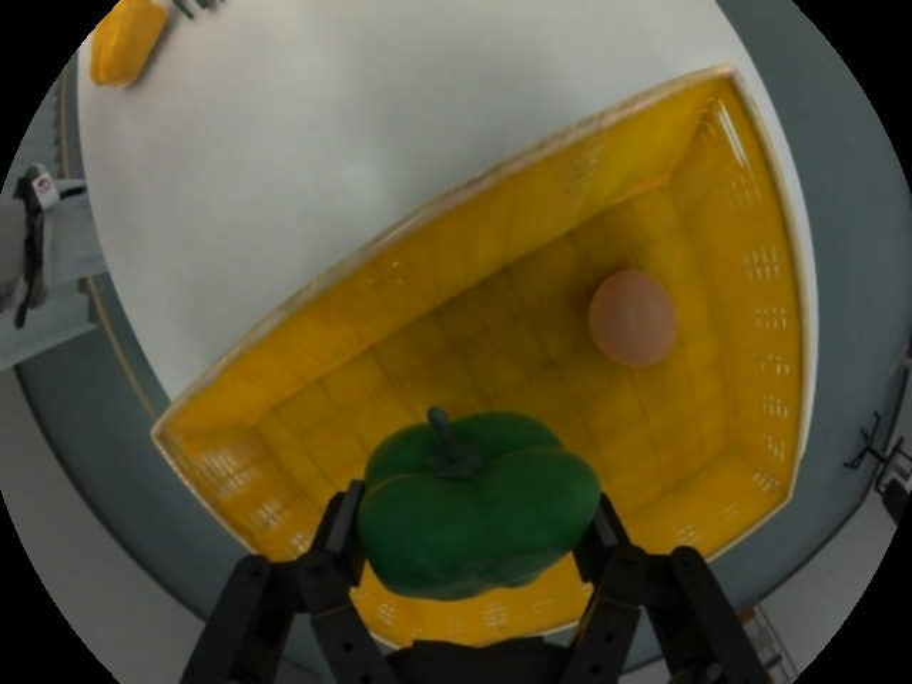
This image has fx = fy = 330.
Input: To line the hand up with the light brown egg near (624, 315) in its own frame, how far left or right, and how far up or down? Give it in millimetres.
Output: Right by 73 mm; up by 64 mm
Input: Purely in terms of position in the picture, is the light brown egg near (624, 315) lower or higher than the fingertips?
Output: Higher
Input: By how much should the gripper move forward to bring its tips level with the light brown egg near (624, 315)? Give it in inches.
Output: 1.5 in
